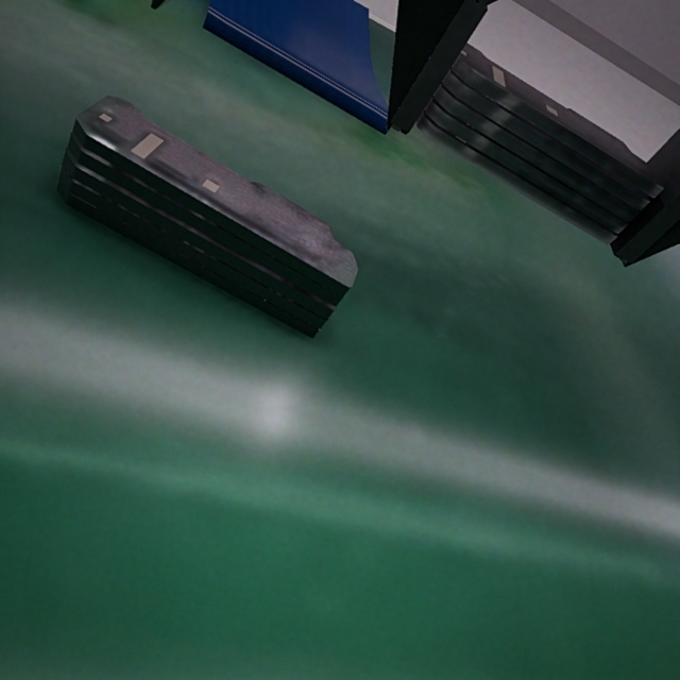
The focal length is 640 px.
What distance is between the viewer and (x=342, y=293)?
0.163 m

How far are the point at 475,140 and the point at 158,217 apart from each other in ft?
0.294

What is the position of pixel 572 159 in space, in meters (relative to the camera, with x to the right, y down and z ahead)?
(0.066, -0.051, 0.180)

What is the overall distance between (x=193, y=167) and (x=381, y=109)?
0.149m

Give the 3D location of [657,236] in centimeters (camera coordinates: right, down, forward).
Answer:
(9.3, -3.0, 18.8)

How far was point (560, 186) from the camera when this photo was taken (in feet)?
0.609

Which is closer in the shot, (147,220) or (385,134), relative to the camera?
(147,220)

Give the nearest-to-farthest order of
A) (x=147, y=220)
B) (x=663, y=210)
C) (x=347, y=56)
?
1. (x=147, y=220)
2. (x=663, y=210)
3. (x=347, y=56)

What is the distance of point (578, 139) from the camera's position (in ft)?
0.578

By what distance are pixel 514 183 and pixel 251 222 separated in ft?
0.261

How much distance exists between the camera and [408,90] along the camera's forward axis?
6.70 inches

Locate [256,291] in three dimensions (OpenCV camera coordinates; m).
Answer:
(-0.022, -0.013, 0.168)

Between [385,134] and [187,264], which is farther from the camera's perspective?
[385,134]

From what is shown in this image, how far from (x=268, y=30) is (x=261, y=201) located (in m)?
0.161

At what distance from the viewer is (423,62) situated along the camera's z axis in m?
0.165

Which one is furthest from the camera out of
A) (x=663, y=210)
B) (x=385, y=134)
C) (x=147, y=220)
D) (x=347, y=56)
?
(x=347, y=56)

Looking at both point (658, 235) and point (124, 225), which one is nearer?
point (124, 225)

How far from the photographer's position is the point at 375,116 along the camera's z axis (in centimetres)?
28.5

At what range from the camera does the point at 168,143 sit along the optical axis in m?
0.163

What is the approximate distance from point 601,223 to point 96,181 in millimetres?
143

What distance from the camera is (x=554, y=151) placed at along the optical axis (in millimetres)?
179

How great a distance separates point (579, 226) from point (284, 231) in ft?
0.300

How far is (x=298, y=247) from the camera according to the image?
0.531ft
